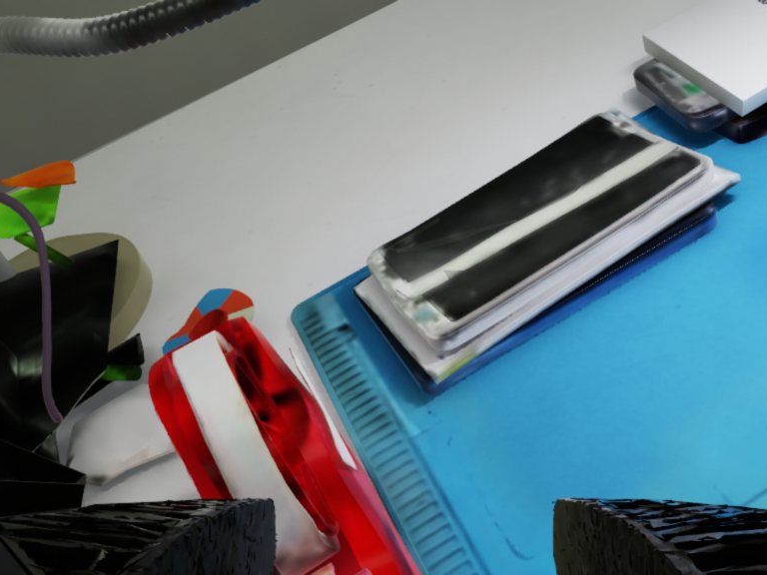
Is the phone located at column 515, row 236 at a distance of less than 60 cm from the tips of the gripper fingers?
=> yes
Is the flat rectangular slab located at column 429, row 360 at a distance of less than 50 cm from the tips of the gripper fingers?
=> yes
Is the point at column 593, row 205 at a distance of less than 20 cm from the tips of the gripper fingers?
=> no
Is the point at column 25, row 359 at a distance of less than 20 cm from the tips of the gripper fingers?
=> no
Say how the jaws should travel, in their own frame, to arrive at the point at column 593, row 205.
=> right 8.4 cm / up 7.6 cm / forward 29.2 cm
